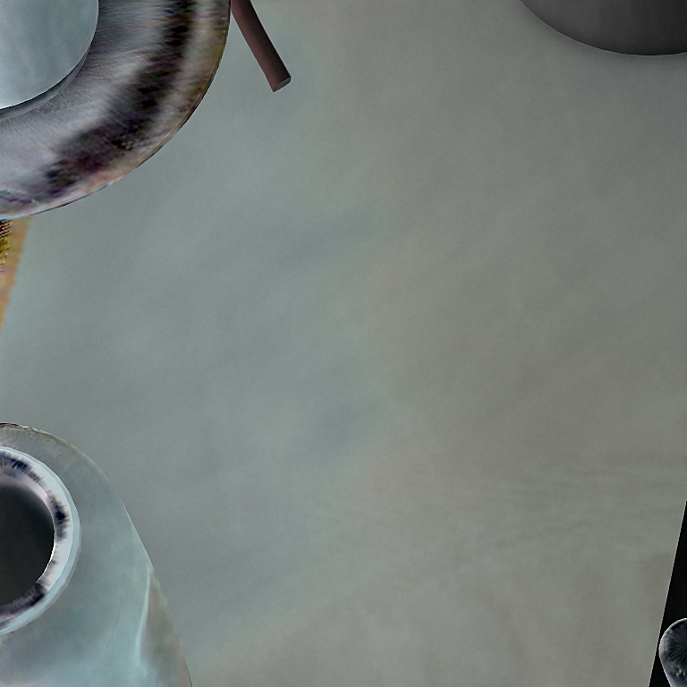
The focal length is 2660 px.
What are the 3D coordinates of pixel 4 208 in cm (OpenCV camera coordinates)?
(-7.6, -3.0, 59.9)

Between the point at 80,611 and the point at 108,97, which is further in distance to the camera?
the point at 108,97

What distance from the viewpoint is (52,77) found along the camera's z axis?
0.608 meters

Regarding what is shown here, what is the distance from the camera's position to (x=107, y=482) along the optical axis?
1.697ft

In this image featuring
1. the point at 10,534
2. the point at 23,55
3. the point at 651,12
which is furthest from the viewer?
the point at 651,12

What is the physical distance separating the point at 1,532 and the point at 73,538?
4.7 centimetres

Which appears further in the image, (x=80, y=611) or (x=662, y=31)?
(x=662, y=31)

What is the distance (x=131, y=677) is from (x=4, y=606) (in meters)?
0.040

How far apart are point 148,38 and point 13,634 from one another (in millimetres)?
181

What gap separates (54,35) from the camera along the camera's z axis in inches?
23.54

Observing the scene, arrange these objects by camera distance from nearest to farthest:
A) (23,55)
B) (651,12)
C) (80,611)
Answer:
(80,611)
(23,55)
(651,12)

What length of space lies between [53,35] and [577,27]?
213 mm

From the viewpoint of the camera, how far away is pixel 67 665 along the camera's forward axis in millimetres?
501

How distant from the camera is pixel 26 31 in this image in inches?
23.22

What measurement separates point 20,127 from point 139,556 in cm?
13.7

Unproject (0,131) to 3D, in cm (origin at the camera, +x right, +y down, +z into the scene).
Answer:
(-7.9, -4.9, 61.4)

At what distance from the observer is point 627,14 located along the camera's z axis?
29.56 inches

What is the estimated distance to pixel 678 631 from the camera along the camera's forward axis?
0.484m

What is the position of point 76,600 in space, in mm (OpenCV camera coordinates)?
(-50, 48, 501)

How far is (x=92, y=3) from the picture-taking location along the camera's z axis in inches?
24.11

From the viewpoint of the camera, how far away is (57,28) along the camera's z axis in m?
0.597

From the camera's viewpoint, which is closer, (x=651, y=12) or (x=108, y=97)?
(x=108, y=97)
